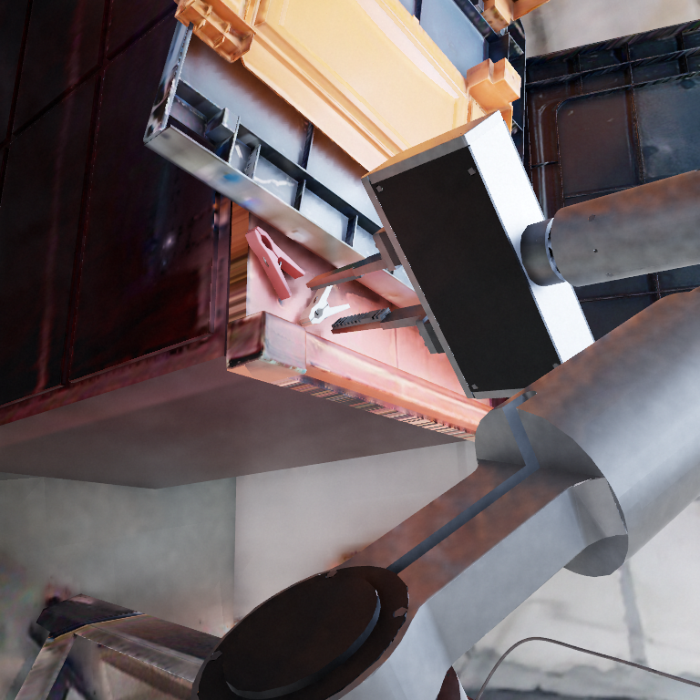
[request] Which would the camera see as farther away: the white clothes peg @ (308, 318) or the point at (570, 159)?
[reply] The point at (570, 159).
[request] Which would the camera see as farther away: the pink clothes peg @ (269, 256) or the point at (599, 85)?
[reply] The point at (599, 85).
[request] Which would the camera see as farther away: the point at (699, 81) or the point at (140, 107)?
[reply] The point at (699, 81).
[request] Which would the camera see as farther away: the point at (392, 538) or the point at (620, 328)?
[reply] The point at (620, 328).
